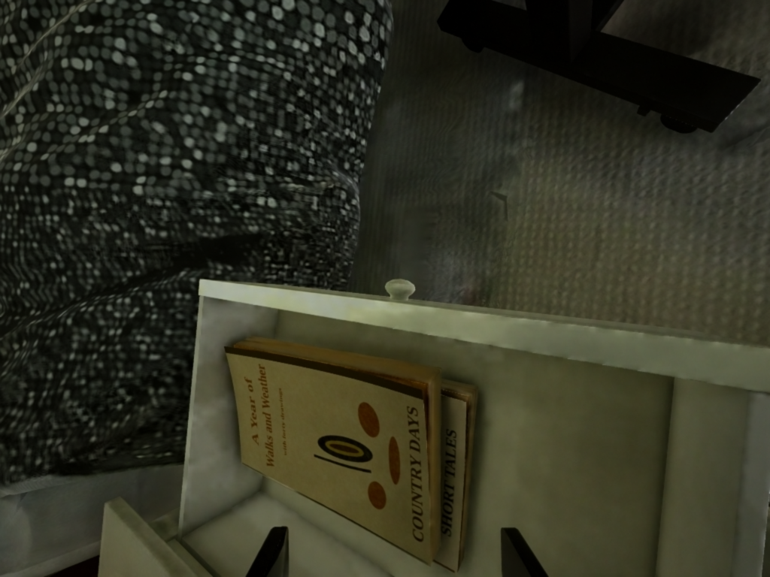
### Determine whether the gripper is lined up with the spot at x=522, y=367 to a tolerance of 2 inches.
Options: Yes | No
No

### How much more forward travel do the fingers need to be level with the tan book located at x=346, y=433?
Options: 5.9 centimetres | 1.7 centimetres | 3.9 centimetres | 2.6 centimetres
5.9 centimetres

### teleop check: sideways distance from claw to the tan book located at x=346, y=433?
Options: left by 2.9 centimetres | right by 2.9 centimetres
left by 2.9 centimetres

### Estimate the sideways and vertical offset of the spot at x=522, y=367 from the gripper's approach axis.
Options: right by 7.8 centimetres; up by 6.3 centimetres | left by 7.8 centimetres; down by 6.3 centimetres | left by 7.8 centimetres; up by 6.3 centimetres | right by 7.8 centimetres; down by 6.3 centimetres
right by 7.8 centimetres; up by 6.3 centimetres

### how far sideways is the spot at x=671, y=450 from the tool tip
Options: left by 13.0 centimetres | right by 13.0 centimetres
right by 13.0 centimetres

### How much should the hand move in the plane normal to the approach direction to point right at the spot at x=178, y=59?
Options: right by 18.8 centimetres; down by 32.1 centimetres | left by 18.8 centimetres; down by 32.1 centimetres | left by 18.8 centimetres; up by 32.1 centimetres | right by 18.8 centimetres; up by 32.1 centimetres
left by 18.8 centimetres; up by 32.1 centimetres

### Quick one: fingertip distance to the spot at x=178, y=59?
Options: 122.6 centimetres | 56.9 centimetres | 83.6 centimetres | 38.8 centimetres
38.8 centimetres

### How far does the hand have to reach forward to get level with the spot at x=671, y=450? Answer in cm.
0.5 centimetres

